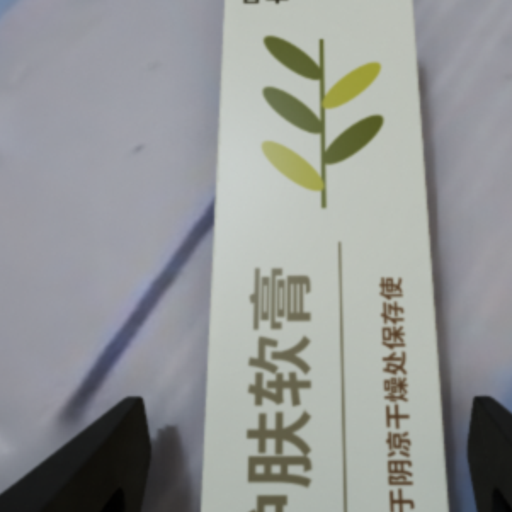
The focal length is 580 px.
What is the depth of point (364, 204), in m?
0.101
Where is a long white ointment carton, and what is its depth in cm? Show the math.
Pixel: (341, 215)
Edge pixels: (210, 301), (433, 301)
Size in the image = 433 - 210 = 223 px
Actual size ≈ 3.7 cm
Distance from the camera = focal length * actual size / size in the image = 580 * 3.7 / 223 = 9.6 cm
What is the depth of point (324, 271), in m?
0.098
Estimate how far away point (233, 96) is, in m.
0.108
